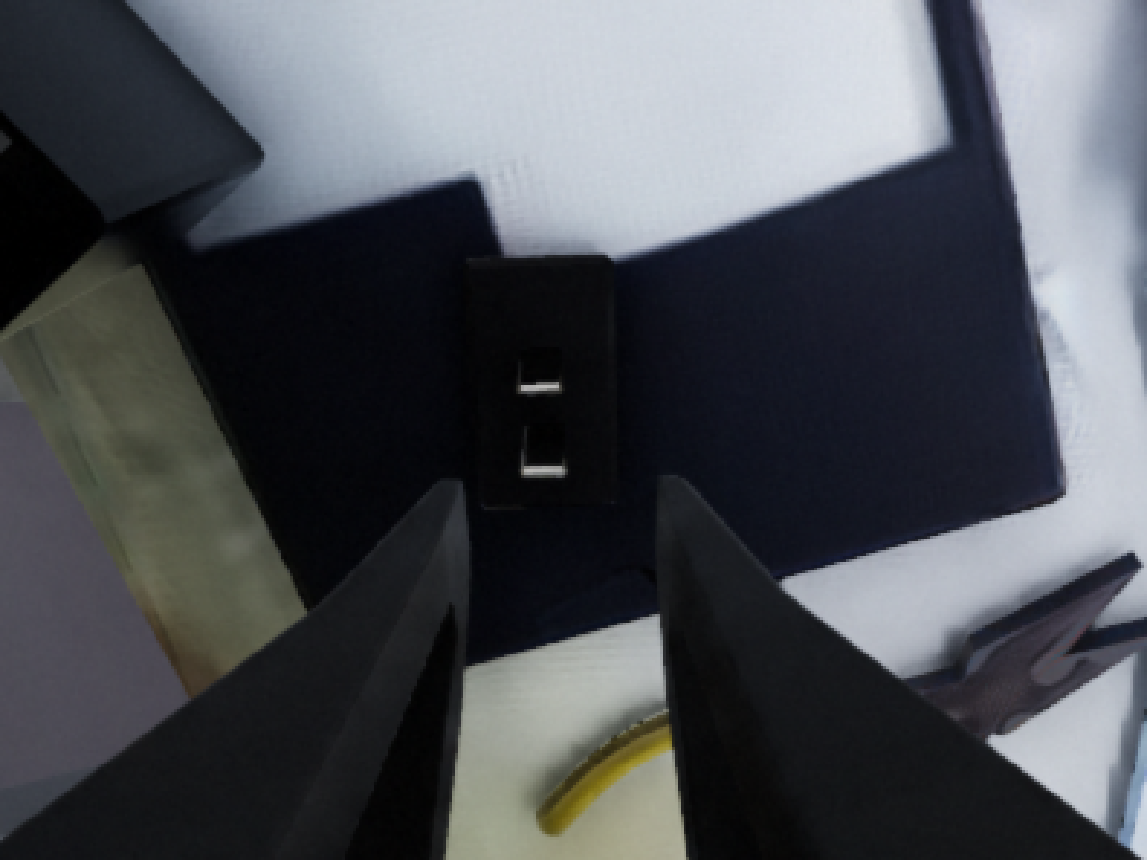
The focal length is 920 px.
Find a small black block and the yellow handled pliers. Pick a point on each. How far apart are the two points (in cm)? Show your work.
Small black block: at (554, 311), depth ≈ 14.1 cm
Yellow handled pliers: at (1026, 673), depth ≈ 16.8 cm
Offset in the image plane ≈ 10.9 cm
Depth offset = 16.8 − 14.1 = 2.7 cm
Straight-line distance = √(offset in the image plane² + depth offset²) = √(10.9² + 2.7²) = 11.2 cm
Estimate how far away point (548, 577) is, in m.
0.162
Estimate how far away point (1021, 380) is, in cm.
15.3
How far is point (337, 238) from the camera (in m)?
0.144
